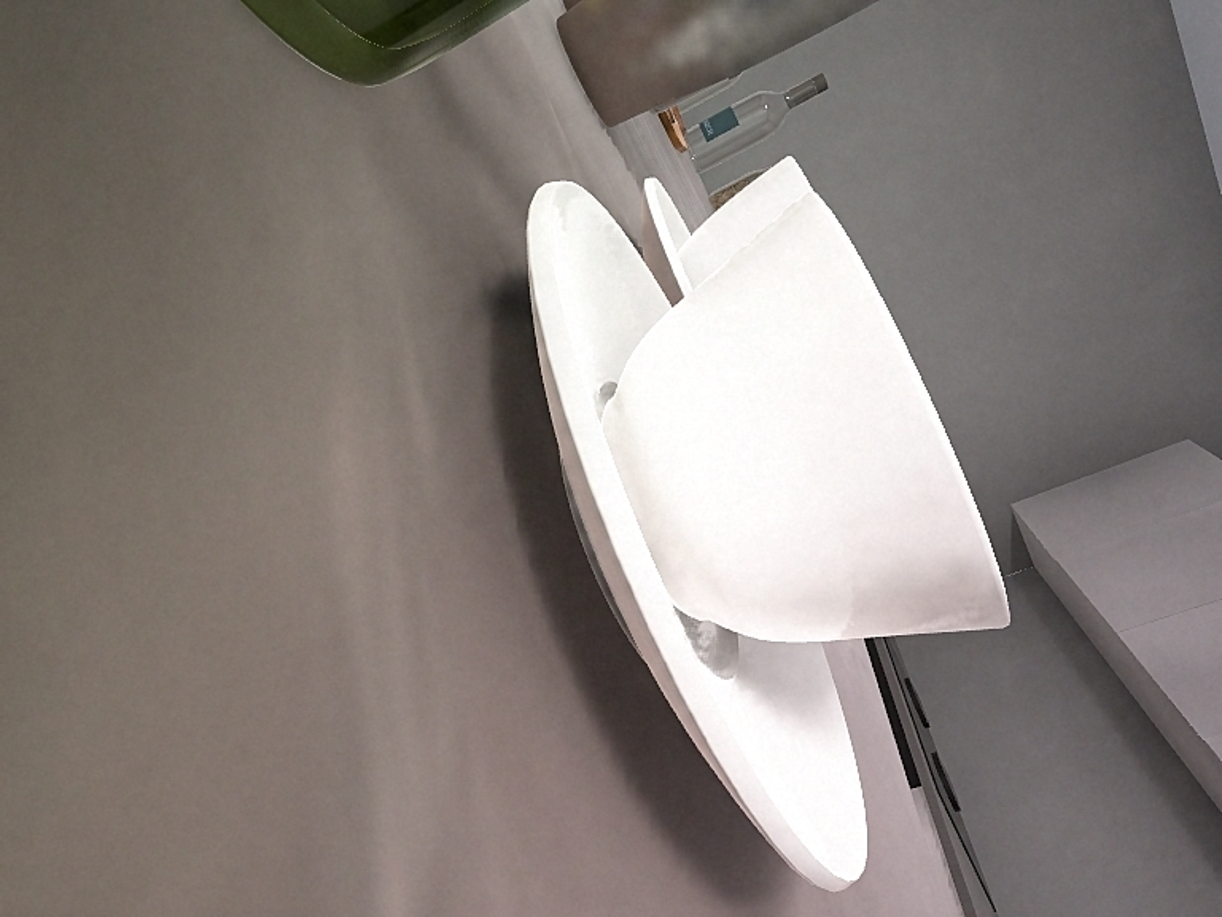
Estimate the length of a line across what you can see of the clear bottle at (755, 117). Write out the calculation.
Physical size: about 8.6 cm
Endpoints: (745, 97), (767, 138)
Apparent size = sqrt((767 - 745)^2 + (138 - 97)^2) = 47 px
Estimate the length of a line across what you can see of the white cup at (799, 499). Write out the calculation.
Physical size: about 7.0 cm
Endpoints: (705, 278), (859, 638)
Apparent size = sqrt((859 - 705)^2 + (638 - 278)^2) = 392 px
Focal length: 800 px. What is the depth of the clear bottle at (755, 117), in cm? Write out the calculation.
Depth = focal length * physical size / apparent size = 800 * 8.6 / 47 = 146.4 cm
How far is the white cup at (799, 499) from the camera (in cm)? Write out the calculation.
Depth = focal length * physical size / apparent size = 800 * 7.0 / 392 = 14.3 cm
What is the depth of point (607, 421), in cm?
15.8
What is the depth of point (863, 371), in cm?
11.9
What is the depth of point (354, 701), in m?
0.074
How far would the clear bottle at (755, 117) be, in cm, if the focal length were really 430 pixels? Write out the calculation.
Depth = focal length * physical size / apparent size = 430 * 8.6 / 47 = 78.7 cm
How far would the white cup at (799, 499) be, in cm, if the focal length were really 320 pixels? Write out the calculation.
Depth = focal length * physical size / apparent size = 320 * 7.0 / 392 = 5.7 cm
